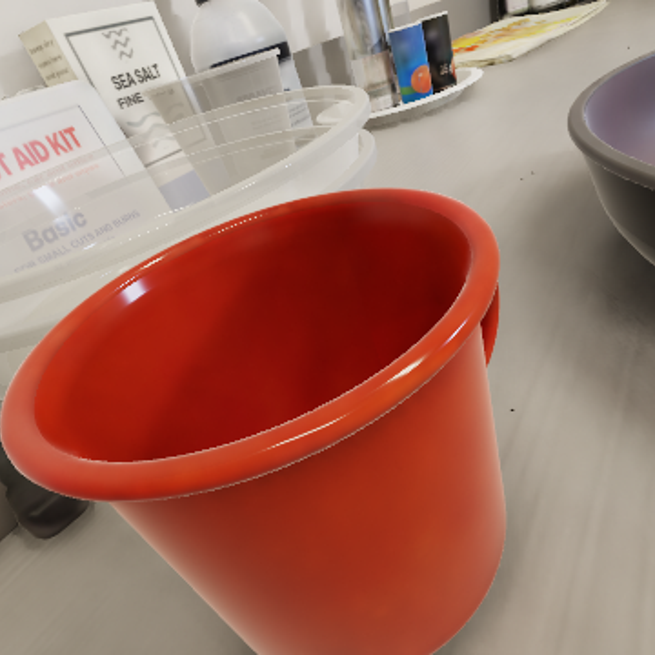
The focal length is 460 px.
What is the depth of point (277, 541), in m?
0.066
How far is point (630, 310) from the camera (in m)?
0.177
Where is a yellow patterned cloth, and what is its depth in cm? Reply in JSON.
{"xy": [468, 55], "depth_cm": 78.0}
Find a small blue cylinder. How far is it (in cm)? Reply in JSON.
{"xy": [415, 62], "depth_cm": 54.8}
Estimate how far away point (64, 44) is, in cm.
34.5
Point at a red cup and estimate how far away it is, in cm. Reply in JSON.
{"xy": [330, 373], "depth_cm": 15.1}
